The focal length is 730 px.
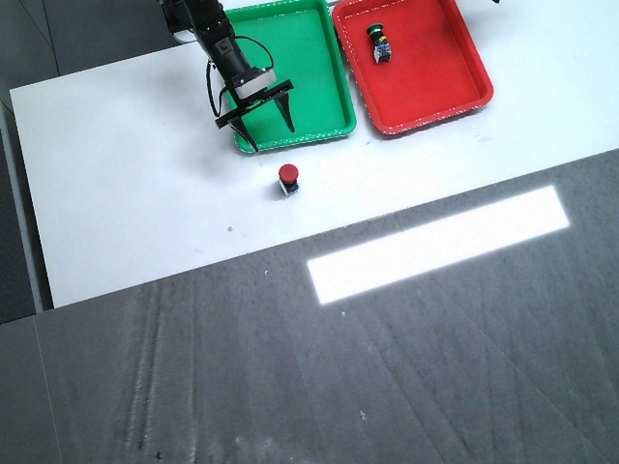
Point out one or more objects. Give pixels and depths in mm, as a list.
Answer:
- green button (377, 31): 1515 mm
- red button (289, 177): 1386 mm

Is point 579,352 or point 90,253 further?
point 90,253

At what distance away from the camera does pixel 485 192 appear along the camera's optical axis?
135.9 cm

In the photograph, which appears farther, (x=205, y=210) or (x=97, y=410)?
(x=205, y=210)

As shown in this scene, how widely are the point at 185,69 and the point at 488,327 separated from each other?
80.3cm

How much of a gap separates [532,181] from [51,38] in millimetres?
1698

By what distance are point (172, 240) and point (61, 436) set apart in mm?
410

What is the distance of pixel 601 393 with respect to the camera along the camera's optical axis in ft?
4.146

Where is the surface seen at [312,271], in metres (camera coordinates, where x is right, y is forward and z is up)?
(0.006, 1.319, -0.070)

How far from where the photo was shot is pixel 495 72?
1.530 metres

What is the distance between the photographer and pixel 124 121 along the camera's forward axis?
1497 mm

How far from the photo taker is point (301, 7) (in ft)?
5.109

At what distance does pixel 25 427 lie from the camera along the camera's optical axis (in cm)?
124.7

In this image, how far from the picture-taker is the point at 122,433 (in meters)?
1.245

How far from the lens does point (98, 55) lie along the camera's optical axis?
2365 mm

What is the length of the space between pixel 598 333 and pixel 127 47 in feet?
5.657

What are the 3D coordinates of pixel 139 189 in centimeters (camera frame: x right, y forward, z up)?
(-33.7, 145.8, 8.4)

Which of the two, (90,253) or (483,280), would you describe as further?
(90,253)
